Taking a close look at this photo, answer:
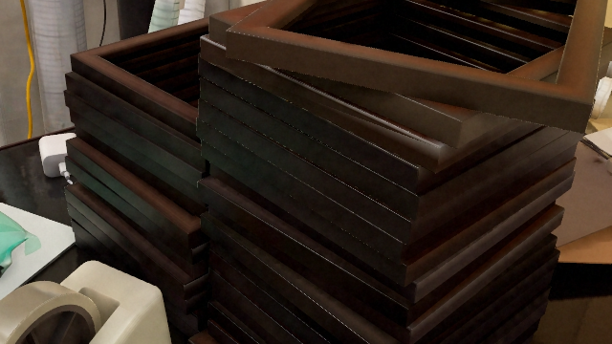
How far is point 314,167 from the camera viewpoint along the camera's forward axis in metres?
0.397

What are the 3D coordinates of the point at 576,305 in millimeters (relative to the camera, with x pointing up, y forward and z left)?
(-116, 626, -234)

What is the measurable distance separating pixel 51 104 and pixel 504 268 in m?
1.034

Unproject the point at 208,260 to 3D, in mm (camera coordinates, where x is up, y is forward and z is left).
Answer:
(-66, 539, 72)

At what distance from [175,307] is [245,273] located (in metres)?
0.097

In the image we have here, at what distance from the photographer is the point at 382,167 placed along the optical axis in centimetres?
36.0

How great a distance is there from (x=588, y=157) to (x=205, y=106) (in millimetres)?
472

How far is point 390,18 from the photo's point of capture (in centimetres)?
53.9

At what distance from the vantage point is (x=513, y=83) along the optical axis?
32.3 centimetres

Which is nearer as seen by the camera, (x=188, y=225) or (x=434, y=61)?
(x=434, y=61)

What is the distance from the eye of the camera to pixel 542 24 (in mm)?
454

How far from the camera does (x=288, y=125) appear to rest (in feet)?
1.328

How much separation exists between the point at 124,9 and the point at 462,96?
987mm

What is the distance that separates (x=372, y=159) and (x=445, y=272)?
0.289 ft

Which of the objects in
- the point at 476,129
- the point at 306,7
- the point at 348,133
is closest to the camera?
the point at 476,129

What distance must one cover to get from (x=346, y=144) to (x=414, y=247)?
0.064 meters

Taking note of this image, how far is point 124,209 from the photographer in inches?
22.58

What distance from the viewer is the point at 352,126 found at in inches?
14.43

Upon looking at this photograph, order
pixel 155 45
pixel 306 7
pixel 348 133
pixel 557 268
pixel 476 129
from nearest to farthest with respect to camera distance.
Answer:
1. pixel 476 129
2. pixel 348 133
3. pixel 306 7
4. pixel 155 45
5. pixel 557 268

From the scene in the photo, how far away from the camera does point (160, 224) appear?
53.7 centimetres

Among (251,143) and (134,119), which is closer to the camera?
(251,143)

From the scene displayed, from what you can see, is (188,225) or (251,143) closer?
(251,143)

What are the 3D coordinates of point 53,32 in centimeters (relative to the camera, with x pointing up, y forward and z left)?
(23.8, 122.5, 42.9)
